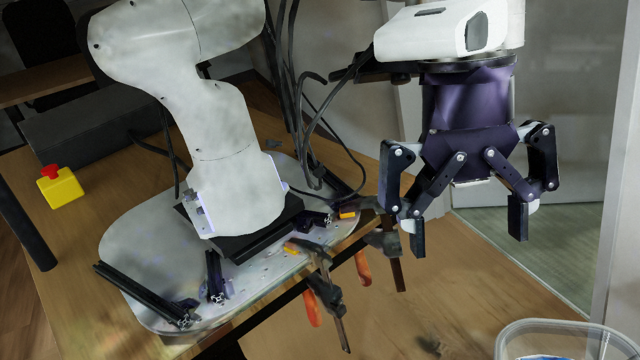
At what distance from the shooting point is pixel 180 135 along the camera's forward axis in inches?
53.39

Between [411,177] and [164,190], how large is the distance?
1.880 ft

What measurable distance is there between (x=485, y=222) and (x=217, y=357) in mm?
1532

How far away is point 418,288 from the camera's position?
1813mm

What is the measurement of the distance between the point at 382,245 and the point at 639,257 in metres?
0.60

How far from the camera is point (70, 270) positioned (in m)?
0.92

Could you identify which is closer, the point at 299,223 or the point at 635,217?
the point at 299,223

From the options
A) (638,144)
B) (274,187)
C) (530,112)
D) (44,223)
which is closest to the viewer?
(274,187)

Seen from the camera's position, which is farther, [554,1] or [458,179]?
[554,1]

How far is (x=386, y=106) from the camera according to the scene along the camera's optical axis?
1.96 m

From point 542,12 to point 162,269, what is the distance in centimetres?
150.3

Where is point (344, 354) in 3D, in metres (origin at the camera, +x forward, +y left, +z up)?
(1.630, -0.083, -0.600)

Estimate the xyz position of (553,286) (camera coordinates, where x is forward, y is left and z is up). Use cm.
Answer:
(168.4, -83.1, -37.9)

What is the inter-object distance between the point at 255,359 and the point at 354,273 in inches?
20.49

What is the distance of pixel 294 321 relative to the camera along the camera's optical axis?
5.904 ft

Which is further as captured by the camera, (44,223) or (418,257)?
(44,223)

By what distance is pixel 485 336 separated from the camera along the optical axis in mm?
1574

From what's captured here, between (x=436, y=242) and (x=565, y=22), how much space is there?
3.151 feet

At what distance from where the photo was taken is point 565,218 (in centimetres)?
195.9

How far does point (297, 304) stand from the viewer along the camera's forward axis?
1873 mm

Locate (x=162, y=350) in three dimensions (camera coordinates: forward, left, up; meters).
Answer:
(0.704, 0.234, -0.253)

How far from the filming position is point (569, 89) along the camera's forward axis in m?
1.76

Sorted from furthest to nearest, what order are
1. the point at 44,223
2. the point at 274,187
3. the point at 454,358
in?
the point at 454,358 > the point at 44,223 > the point at 274,187
